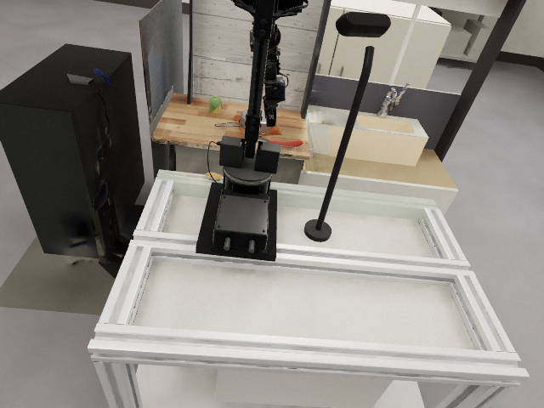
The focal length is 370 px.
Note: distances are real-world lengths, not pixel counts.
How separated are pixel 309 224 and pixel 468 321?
1.109 ft

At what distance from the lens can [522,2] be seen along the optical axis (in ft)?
2.83

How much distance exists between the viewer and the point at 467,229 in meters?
1.60

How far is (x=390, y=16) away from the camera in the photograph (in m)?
1.43

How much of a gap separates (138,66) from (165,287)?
220.8cm

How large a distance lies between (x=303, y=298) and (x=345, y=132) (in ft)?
0.98

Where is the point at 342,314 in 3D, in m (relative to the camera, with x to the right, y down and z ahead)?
(0.121, 0.191, 0.632)

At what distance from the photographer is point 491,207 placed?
1.75 meters

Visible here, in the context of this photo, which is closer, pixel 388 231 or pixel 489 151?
pixel 388 231

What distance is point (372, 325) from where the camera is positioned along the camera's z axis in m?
0.62

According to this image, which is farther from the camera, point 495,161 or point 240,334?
point 495,161

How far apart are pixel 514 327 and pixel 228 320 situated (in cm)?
111.6

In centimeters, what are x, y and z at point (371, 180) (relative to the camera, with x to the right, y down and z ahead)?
(27.0, -6.4, 100.3)

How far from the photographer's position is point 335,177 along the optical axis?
2.228 ft

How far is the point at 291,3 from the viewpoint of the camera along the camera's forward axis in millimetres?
509

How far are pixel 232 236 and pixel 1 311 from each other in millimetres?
852

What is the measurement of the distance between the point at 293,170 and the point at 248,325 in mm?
473

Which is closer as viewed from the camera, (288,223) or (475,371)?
(475,371)

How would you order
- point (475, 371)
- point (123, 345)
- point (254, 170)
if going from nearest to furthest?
1. point (123, 345)
2. point (475, 371)
3. point (254, 170)

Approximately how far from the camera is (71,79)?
38.78 inches

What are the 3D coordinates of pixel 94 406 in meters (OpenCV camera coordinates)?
(-0.426, 0.487, 0.883)

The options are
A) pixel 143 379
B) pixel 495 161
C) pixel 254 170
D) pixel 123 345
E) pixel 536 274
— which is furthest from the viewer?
pixel 495 161

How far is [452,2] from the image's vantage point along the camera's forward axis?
0.91m
